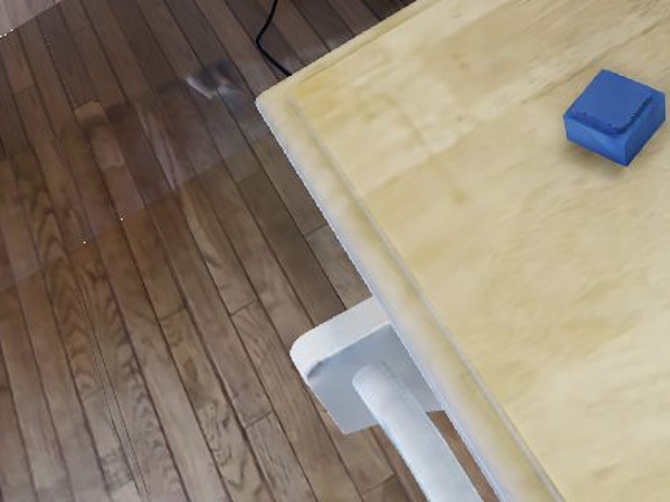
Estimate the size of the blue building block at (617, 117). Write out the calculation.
Real span ≈ 3.9 cm
Endpoints: (577, 98), (654, 134)
Span in pixels = √((654 − 577)² + (134 − 98)²) = 85 px
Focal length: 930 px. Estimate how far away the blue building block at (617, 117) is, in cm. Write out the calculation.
Depth = focal length × real span ÷ span in pixels = 930 × 3.9 ÷ 85 = 42.7 cm
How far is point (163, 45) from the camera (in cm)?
201.9
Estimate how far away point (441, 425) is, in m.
1.32
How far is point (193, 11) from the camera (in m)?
2.05
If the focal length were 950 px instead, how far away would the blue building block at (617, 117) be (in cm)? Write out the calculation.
Depth = focal length × real span ÷ span in pixels = 950 × 3.9 ÷ 85 = 43.6 cm
